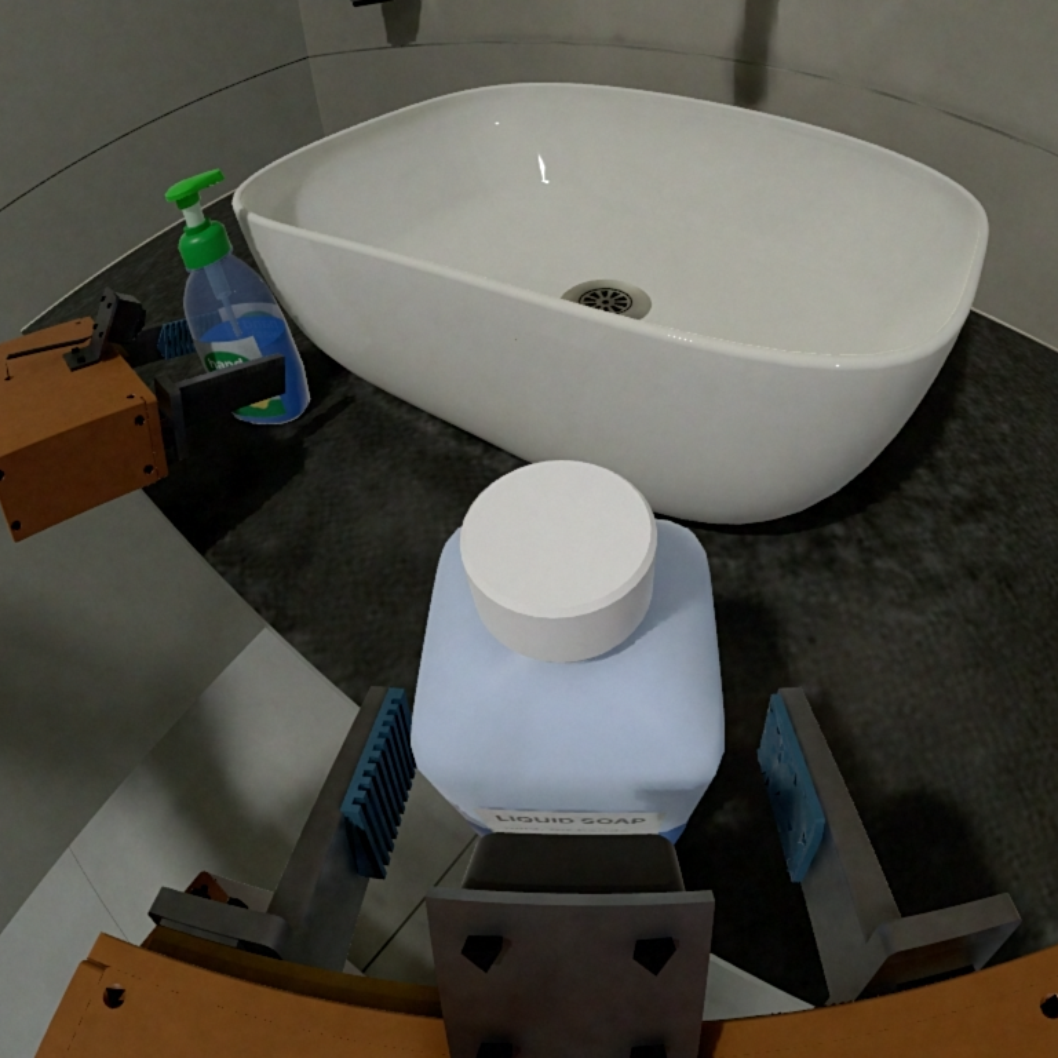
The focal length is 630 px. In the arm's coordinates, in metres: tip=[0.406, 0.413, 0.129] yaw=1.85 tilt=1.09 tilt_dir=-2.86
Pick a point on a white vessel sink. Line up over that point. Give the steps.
White vessel sink: at (566, 307)
Spot straight below the gripper: (591, 812)
Offset right in the picture ≈ -0.006 m
Offset up in the picture ≈ 0.132 m
Picture right, in the arm's axes = (cos(yaw), sin(yaw)) = (cos(1.85), sin(1.85)) = (-0.276, 0.961)
Picture up, in the arm's axes = (-sin(yaw), cos(yaw)) = (-0.961, -0.276)
Move = offset right × picture right + offset up × picture up = -0.006 × (-0.276, 0.961) + 0.132 × (-0.961, -0.276) = (-0.125, -0.042) m
New position = tip + move = (0.406, 0.413) + (-0.125, -0.042) = (0.281, 0.371) m
Length of the move = √((-0.125)² + (-0.042)²) = 0.132 m
Lined up before the move (within 0.02 m)? 0.132 ≥ 0.02, so no
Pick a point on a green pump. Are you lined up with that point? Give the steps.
Green pump: at (205, 241)
Spot straight below the gripper: (591, 812)
Offset right in the picture ≈ -0.205 m
Offset up in the picture ≈ 0.233 m
Picture right, in the arm's axes = (cos(yaw), sin(yaw)) = (cos(1.85), sin(1.85)) = (-0.276, 0.961)
Picture up, in the arm's axes = (-sin(yaw), cos(yaw)) = (-0.961, -0.276)
Move = offset right × picture right + offset up × picture up = -0.205 × (-0.276, 0.961) + 0.233 × (-0.961, -0.276) = (-0.167, -0.261) m
New position = tip + move = (0.406, 0.413) + (-0.167, -0.261) = (0.239, 0.152) m
Length of the move = √((-0.167)² + (-0.261)²) = 0.310 m
Lined up (within 0.02 m)? 0.310 ≥ 0.02, so no
